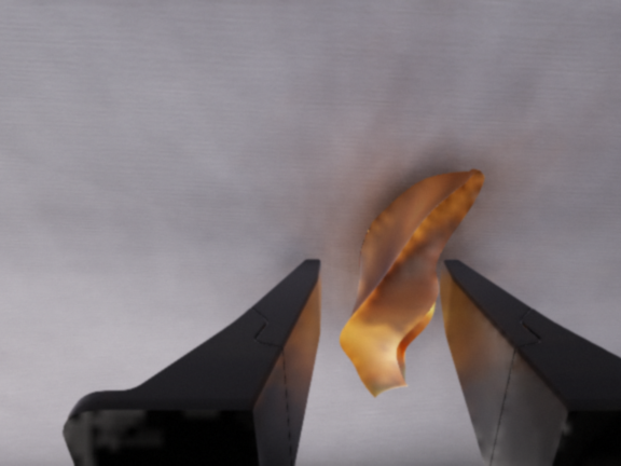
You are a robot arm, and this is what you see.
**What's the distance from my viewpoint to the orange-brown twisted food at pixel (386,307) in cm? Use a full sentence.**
From the lens, the orange-brown twisted food at pixel (386,307) is about 14.9 centimeters away.

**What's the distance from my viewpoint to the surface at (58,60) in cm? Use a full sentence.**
From the lens, the surface at (58,60) is about 12.4 centimeters away.

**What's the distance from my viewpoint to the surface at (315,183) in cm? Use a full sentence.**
From the lens, the surface at (315,183) is about 14.7 centimeters away.

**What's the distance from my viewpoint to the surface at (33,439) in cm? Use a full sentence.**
From the lens, the surface at (33,439) is about 27.2 centimeters away.

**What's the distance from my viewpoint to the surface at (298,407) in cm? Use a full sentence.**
From the lens, the surface at (298,407) is about 13.4 centimeters away.

